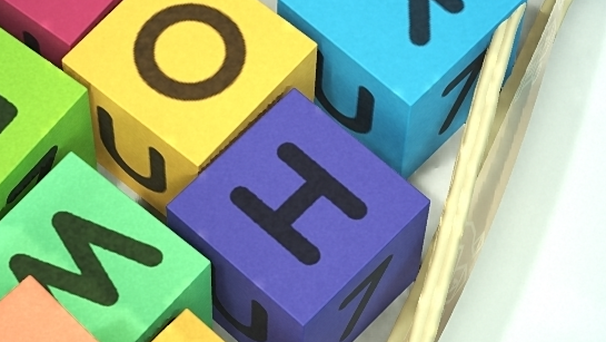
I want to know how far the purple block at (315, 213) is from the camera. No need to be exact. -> Approximately 23 inches
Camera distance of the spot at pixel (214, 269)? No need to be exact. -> Approximately 23 inches
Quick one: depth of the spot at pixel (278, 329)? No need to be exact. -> Approximately 23 inches
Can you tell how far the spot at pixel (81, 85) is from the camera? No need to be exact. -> Approximately 23 inches
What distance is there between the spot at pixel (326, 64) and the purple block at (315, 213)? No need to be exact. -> Approximately 2 inches
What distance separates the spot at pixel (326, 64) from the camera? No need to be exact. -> Approximately 24 inches
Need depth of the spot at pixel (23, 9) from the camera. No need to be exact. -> Approximately 24 inches
